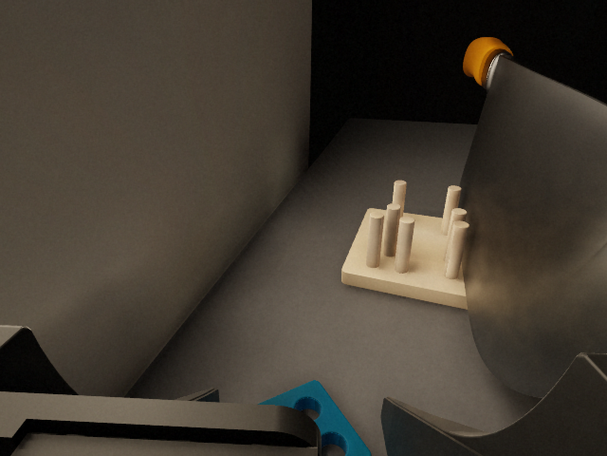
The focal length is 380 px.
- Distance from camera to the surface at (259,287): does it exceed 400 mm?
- No.
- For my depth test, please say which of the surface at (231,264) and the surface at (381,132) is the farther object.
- The surface at (381,132) is more distant.
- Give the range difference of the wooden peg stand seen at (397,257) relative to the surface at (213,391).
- By about 110 mm.
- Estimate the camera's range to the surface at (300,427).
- It's 39 mm away.
